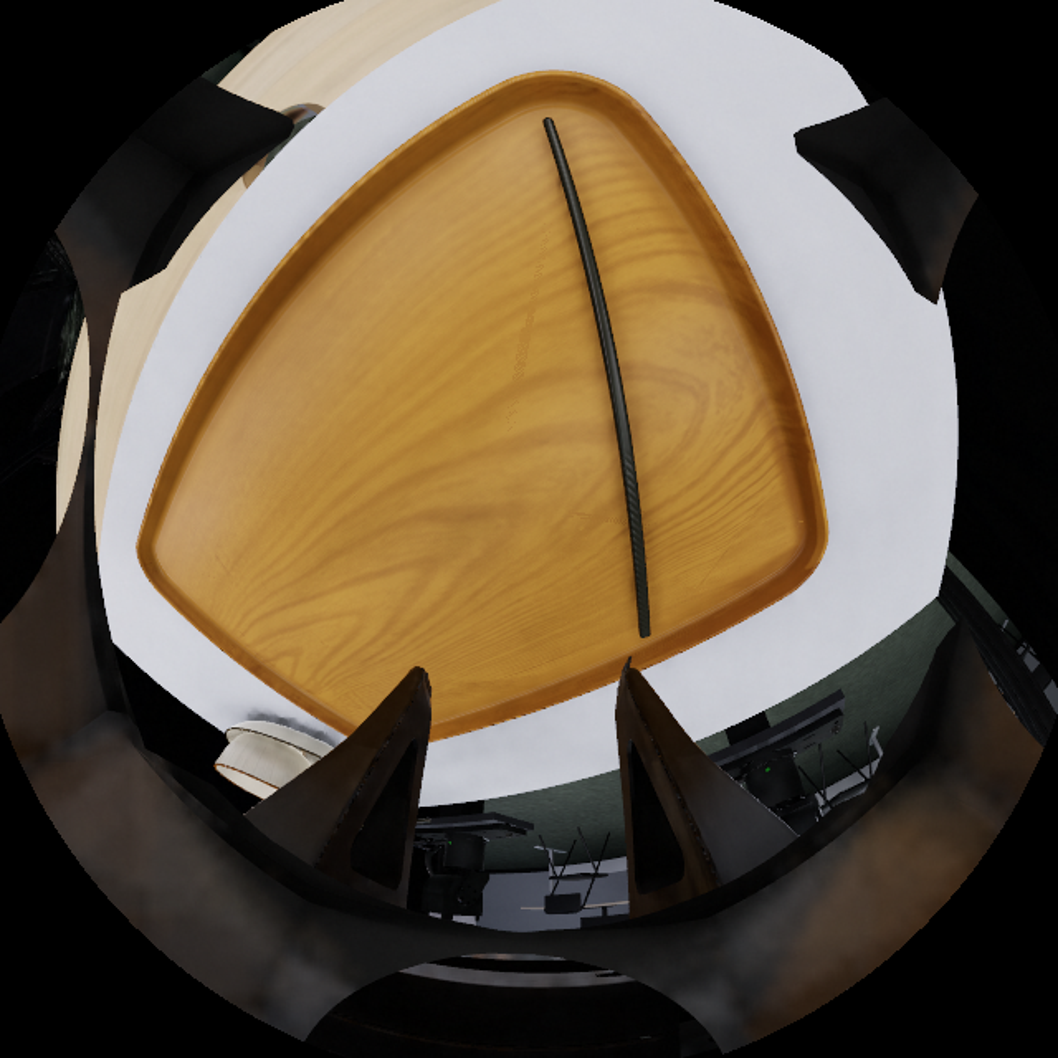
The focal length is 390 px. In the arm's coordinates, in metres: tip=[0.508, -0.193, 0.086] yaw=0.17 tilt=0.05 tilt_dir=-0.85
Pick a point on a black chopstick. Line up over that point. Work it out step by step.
Black chopstick: pixel (584, 248)
Where the gripper would land: (526, 524)
Offset right in the image ≈ 0.018 m
Offset up in the image ≈ 0.111 m
Image right, in the arm's axes = (cos(yaw), sin(yaw)) = (cos(0.17), sin(0.17)) = (0.986, 0.169)
Image up, in the arm's axes = (-sin(yaw), cos(yaw)) = (-0.169, 0.986)
Move = offset right × image right + offset up × image up = 0.018 × (0.986, 0.169) + 0.111 × (-0.169, 0.986) = (-0.001, 0.112) m
Target = tip + move = (0.508, -0.193) + (-0.001, 0.112) = (0.507, -0.081) m
Length of the move = √((-0.001)² + 0.112²) = 0.112 m
Lined up before moving (within 0.02 m)? 0.112 ≥ 0.02, so no
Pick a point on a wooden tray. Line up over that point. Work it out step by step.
Wooden tray: pixel (410, 399)
Where the gripper would land: (526, 524)
Offset right in the image ≈ -0.044 m
Offset up in the image ≈ 0.055 m
Image right, in the arm's axes = (cos(yaw), sin(yaw)) = (cos(0.17), sin(0.17)) = (0.986, 0.169)
Image up, in the arm's axes = (-sin(yaw), cos(yaw)) = (-0.169, 0.986)
Move = offset right × image right + offset up × image up = -0.044 × (0.986, 0.169) + 0.055 × (-0.169, 0.986) = (-0.053, 0.047) m
Target = tip + move = (0.508, -0.193) + (-0.053, 0.047) = (0.455, -0.146) m
Length of the move = √((-0.053)² + 0.047²) = 0.071 m
Lined up before moving (within 0.02 m)? 0.071 ≥ 0.02, so no
